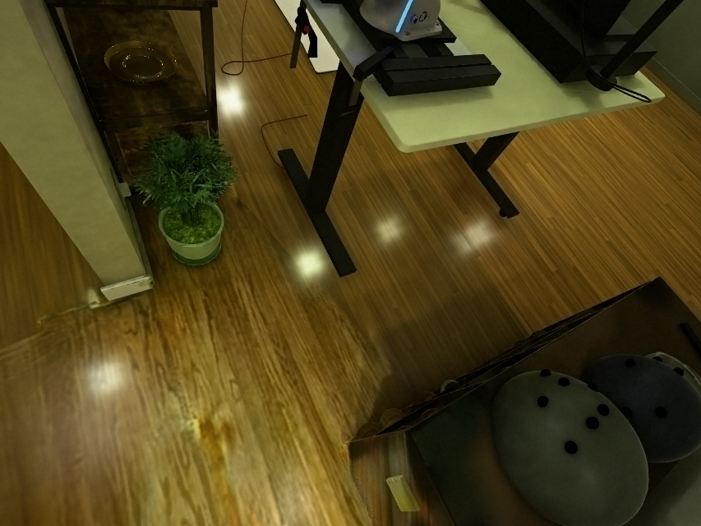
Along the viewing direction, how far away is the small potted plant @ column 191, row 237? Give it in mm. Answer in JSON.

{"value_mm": 1188}

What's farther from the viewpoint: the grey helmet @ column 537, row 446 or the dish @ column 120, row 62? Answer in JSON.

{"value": "dish"}

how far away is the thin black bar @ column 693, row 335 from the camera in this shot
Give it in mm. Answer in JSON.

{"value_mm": 1016}

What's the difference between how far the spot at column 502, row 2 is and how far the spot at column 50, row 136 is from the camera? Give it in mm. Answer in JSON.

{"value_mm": 555}

